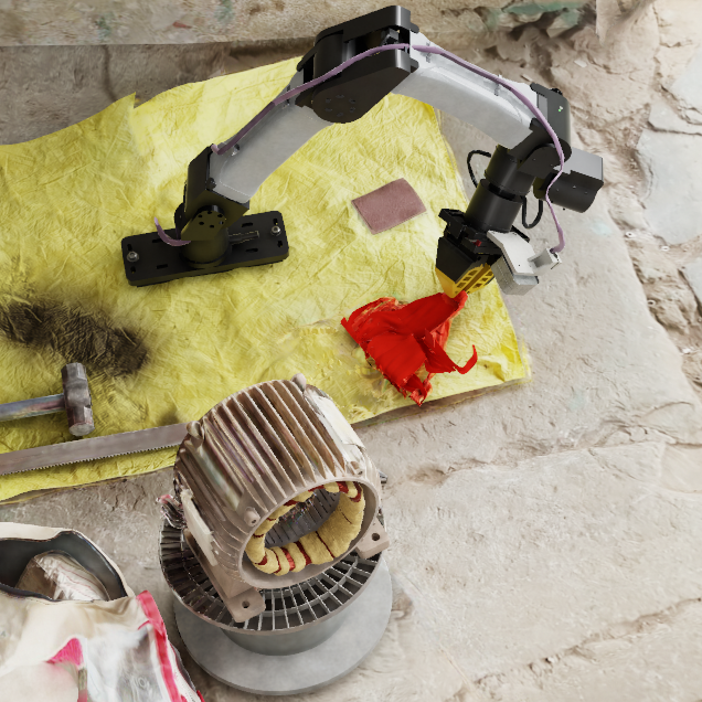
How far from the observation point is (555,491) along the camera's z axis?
10.691 feet

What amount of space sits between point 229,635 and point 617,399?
0.541 m

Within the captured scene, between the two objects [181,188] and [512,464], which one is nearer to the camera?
[512,464]

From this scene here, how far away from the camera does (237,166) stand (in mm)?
3292

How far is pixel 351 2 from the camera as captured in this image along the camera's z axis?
3576 millimetres

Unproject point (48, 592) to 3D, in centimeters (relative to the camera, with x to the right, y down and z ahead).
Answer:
(-32.8, 26.1, 308.5)

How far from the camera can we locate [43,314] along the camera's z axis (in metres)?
3.434

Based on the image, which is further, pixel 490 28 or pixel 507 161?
pixel 490 28

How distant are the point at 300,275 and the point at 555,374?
1.110 ft

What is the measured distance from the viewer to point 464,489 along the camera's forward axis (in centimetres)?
327.2

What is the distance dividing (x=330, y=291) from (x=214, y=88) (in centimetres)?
31.8

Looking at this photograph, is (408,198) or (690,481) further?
(408,198)

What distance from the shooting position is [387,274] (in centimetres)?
343.3

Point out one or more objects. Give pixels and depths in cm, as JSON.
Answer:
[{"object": "red cloth", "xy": [375, 329], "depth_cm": 337.9}, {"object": "long saw blade", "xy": [33, 457], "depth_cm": 331.0}, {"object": "steel hammer", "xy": [80, 402], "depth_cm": 333.0}, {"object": "motor stator", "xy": [280, 503], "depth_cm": 288.9}]

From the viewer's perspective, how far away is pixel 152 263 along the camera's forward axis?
3.444 meters

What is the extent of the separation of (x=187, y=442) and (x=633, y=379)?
2.044 ft

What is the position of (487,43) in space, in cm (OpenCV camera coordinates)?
(17.3, -39.0, 361.8)

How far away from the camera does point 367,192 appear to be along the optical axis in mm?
3504
